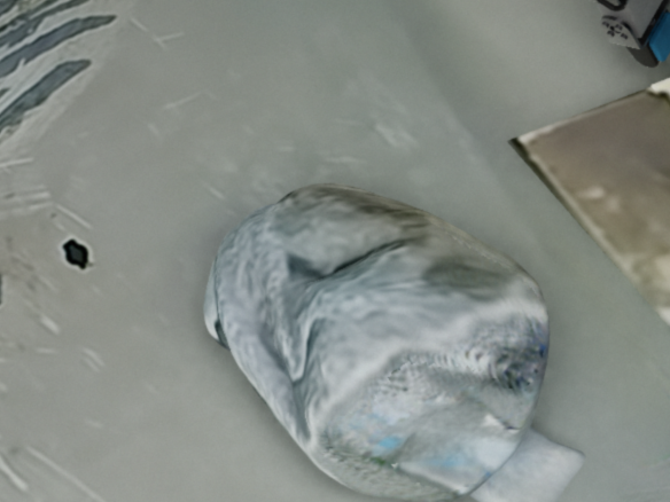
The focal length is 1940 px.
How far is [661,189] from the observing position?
3.319 ft

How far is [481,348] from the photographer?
903 millimetres

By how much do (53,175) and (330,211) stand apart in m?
0.17

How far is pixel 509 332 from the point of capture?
2.982 feet

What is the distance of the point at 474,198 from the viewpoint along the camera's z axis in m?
1.01

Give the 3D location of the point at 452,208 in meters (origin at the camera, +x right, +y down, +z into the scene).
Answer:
(0.061, -0.022, 1.013)

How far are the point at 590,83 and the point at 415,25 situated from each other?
3.95 inches

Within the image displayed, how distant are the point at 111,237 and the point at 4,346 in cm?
8.0

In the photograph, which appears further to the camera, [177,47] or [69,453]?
[177,47]

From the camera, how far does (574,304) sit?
98.9 centimetres

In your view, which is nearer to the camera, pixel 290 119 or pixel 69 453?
pixel 69 453

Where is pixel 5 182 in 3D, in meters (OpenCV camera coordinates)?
(-0.175, -0.036, 1.033)

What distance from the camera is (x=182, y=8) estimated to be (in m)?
1.07

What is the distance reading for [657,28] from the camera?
100.4 cm

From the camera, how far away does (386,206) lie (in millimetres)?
952

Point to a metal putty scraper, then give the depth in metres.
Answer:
[648, 148], 1.022 metres
